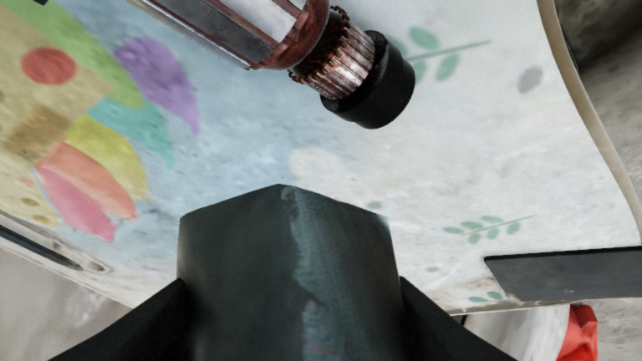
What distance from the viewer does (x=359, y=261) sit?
0.097 metres

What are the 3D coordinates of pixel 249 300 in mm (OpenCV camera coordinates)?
(-14, 24, 88)

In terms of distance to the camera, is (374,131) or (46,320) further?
(46,320)

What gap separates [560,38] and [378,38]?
0.197ft

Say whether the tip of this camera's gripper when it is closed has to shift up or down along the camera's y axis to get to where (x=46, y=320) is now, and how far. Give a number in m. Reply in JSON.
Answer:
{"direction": "down", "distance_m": 0.078}

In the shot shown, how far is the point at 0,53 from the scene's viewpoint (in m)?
0.171

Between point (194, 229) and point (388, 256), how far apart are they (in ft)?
0.153

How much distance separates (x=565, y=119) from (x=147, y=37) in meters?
0.159

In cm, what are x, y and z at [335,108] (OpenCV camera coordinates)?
(0.5, -2.3, 14.2)

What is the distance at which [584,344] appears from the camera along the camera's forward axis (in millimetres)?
840

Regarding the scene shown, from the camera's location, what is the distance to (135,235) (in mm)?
286

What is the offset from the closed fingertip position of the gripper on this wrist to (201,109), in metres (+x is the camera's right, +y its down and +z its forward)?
(-0.042, -0.060, 0.069)

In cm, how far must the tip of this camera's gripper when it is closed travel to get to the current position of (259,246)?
2.8

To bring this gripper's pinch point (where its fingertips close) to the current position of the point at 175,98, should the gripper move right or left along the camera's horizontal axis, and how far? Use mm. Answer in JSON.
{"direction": "left", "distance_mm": 52}

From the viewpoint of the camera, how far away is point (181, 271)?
0.360 feet

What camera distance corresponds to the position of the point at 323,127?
0.618 ft

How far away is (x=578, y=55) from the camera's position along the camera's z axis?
433mm

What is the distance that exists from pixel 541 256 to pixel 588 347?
0.737 metres

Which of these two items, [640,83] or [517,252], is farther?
[640,83]

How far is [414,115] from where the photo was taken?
0.584ft

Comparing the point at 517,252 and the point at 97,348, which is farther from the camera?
the point at 517,252

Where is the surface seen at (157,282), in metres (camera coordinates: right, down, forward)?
(-0.128, 0.080, 0.349)

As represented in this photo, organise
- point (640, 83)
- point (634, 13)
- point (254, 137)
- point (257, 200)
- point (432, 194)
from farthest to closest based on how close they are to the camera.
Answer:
1. point (640, 83)
2. point (634, 13)
3. point (432, 194)
4. point (254, 137)
5. point (257, 200)

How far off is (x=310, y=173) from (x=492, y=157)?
83mm

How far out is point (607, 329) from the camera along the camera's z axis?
100.4 centimetres

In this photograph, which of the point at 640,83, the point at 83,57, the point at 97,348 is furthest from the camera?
the point at 640,83

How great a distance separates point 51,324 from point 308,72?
336 mm
